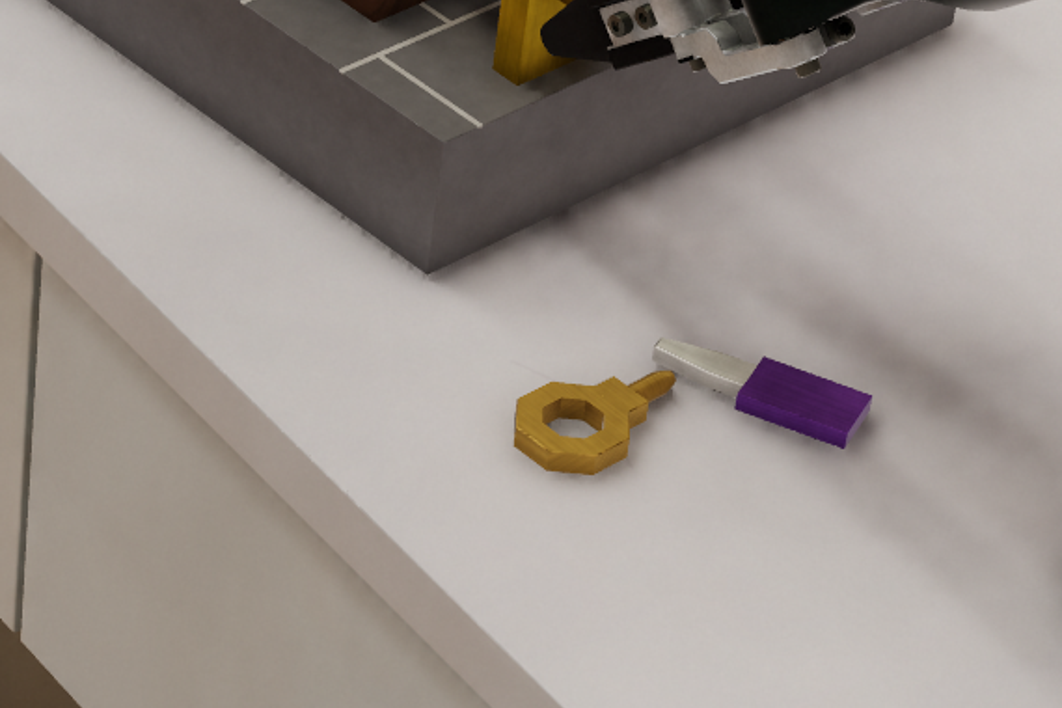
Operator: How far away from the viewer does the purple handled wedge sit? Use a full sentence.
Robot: The scene depth at the purple handled wedge is 1030 millimetres.
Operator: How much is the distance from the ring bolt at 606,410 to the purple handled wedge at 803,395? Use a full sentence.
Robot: The vector from the ring bolt at 606,410 to the purple handled wedge at 803,395 has a length of 49 millimetres.
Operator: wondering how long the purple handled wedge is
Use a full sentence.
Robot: The object referred to as the purple handled wedge is roughly 53 millimetres long.
